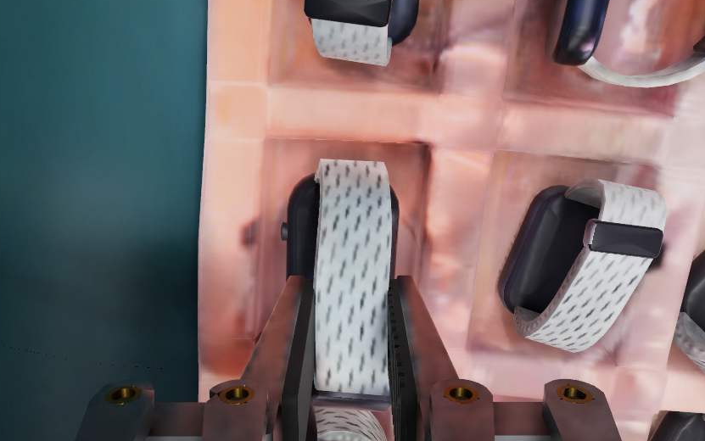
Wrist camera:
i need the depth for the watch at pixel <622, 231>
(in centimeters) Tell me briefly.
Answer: Roughly 19.6cm from the viewpoint.
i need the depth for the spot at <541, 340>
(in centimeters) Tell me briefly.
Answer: Roughly 22.9cm from the viewpoint.
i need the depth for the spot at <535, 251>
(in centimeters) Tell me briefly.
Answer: Roughly 24.3cm from the viewpoint.
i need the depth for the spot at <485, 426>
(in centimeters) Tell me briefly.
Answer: Roughly 10.3cm from the viewpoint.
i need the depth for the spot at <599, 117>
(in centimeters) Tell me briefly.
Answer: Roughly 21.3cm from the viewpoint.
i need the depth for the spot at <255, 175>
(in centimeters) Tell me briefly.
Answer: Roughly 21.6cm from the viewpoint.
